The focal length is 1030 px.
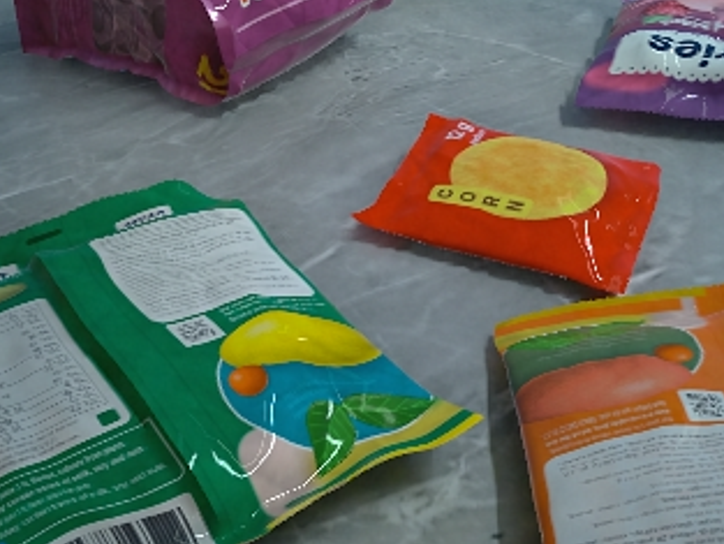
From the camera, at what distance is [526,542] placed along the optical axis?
0.880 ft

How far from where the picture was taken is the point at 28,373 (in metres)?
0.277

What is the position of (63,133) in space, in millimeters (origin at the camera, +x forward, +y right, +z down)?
(451, -130, -61)

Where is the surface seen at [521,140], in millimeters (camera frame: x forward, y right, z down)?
(417, 65, -54)

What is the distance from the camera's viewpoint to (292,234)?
38.9 centimetres

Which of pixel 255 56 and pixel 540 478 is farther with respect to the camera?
pixel 255 56

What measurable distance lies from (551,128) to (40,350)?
0.272 m

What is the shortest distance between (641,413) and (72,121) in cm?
29.8

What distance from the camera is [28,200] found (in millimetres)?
403

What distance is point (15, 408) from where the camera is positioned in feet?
0.875

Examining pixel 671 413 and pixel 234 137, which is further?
pixel 234 137

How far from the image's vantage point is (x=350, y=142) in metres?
0.454

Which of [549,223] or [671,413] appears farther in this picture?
[549,223]

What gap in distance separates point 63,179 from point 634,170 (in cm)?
22.9

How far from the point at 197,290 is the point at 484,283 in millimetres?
110

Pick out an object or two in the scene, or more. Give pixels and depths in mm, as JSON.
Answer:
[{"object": "small red snack packet", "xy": [549, 207], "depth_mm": 376}, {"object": "green snack bag", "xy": [151, 332], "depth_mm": 286}]

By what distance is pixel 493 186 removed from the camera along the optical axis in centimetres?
38.7

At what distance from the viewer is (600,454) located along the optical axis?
0.856ft
